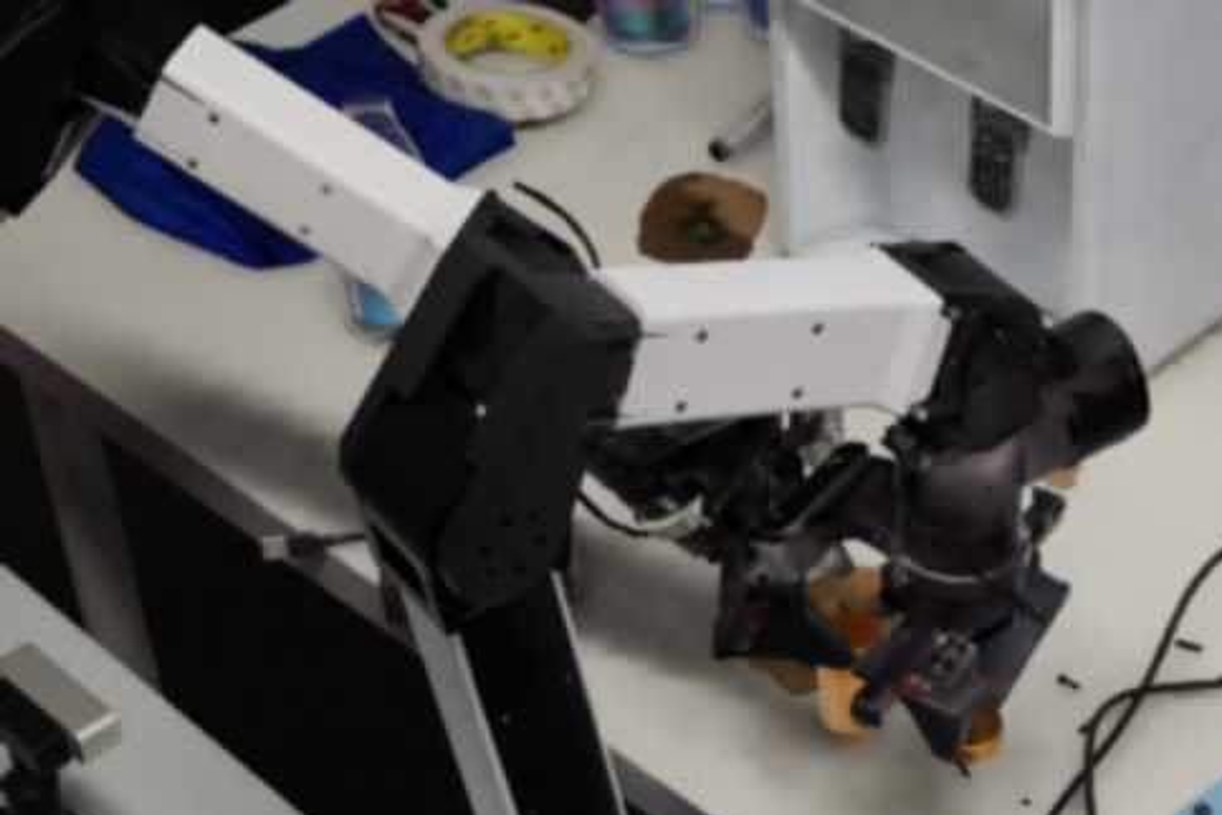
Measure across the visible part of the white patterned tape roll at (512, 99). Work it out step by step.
True size ≈ 11.2 cm
Edge pixels: (418, 59), (594, 59)
Apparent size = 594 - 418 = 176 px
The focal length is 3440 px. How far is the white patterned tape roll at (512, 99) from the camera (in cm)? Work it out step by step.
Depth = focal length * true size / apparent size = 3440 * 11.2 / 176 = 218.9 cm
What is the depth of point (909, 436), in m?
1.496
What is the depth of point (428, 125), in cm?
215.7
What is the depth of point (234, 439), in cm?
198.0
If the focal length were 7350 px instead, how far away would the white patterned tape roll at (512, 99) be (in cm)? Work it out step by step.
Depth = focal length * true size / apparent size = 7350 * 11.2 / 176 = 467.7 cm
